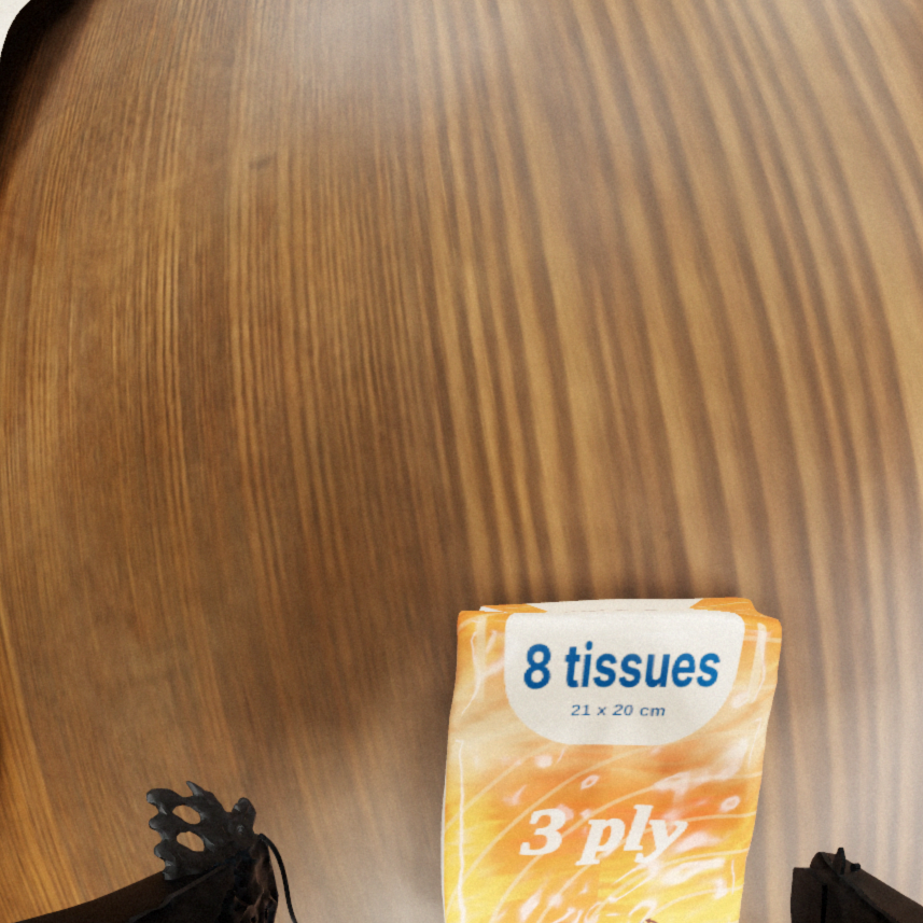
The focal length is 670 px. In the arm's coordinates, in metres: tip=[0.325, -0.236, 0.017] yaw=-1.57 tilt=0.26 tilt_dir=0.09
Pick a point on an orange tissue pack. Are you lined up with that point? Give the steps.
Orange tissue pack: pixel (577, 728)
Spot straight below the gripper: (535, 844)
Gap right in the image ≈ 0.006 m
Gap up in the image ≈ 0.023 m
Image right, in the arm's axes = (cos(yaw), sin(yaw)) = (cos(-1.57), sin(-1.57)) = (0.001, -1.000)
Image up, in the arm's axes = (-sin(yaw), cos(yaw)) = (1.000, 0.001)
Move = gap right · image right + gap up · image up = 0.006 · (0.001, -1.000) + 0.023 · (1.000, 0.001) = (0.023, -0.006) m
New position = tip + move = (0.325, -0.236) + (0.023, -0.006) = (0.348, -0.242) m
Length of the move = √(0.023² + (-0.006)²) = 0.024 m
Lined up (within 0.02 m)? 0.024 ≥ 0.02, so no
